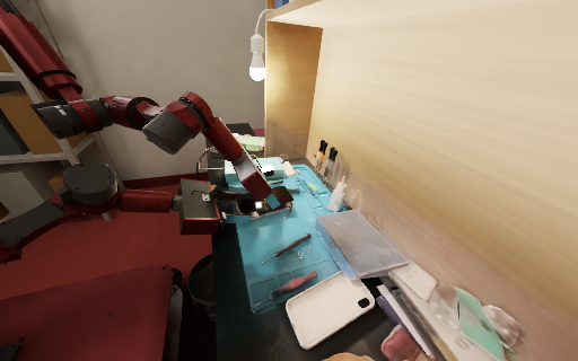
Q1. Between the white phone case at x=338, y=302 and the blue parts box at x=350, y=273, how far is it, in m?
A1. Approx. 0.060 m

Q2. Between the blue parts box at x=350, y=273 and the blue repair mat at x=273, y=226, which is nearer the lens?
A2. The blue parts box

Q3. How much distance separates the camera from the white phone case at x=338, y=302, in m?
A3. Approx. 0.368 m

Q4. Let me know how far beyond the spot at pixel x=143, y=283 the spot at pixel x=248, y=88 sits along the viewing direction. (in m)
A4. Approx. 0.864 m

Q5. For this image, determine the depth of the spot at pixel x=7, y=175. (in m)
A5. Approx. 1.144 m

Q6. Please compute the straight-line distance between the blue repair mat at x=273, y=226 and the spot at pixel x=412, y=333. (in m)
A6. Approx. 0.340 m

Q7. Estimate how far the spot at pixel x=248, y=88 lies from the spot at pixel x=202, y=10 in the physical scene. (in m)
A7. Approx. 0.547 m

